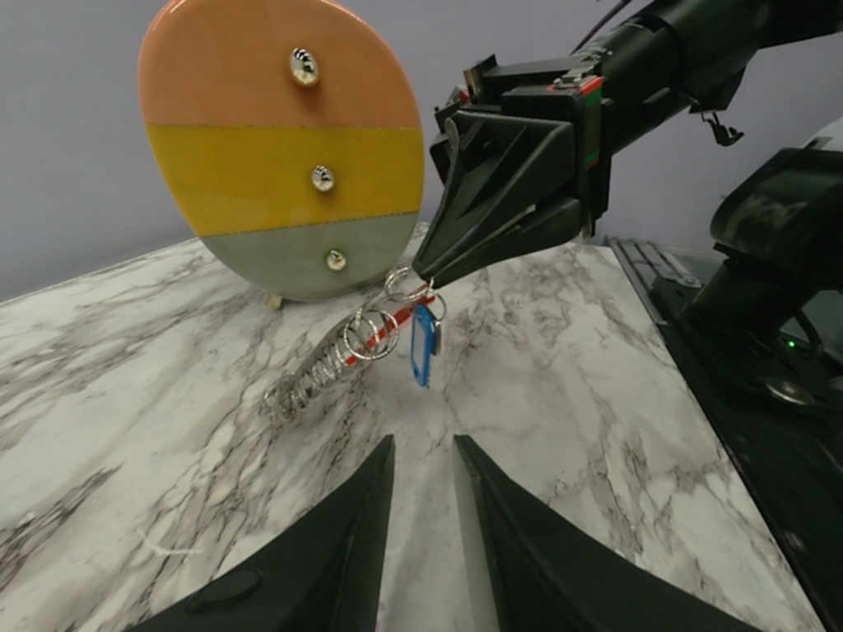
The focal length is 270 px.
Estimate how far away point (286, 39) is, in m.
0.19
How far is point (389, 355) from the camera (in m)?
0.25
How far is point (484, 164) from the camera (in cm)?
15.2
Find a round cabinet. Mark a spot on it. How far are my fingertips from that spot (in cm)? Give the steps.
Where the fingertips would meet: at (426, 430), depth ≈ 10.6 cm
Round cabinet: at (329, 112), depth ≈ 22.6 cm
Forward = object depth − fingertip depth = 22.6 − 10.6 = 12.0 cm
Right of the fingertips ≈ -8.0 cm
Down from the fingertips ≈ -21.8 cm
Total distance = √(forward² + right² + down²) = √(12.0² + (-8.0)² + (-21.8)²) = 26.1 cm
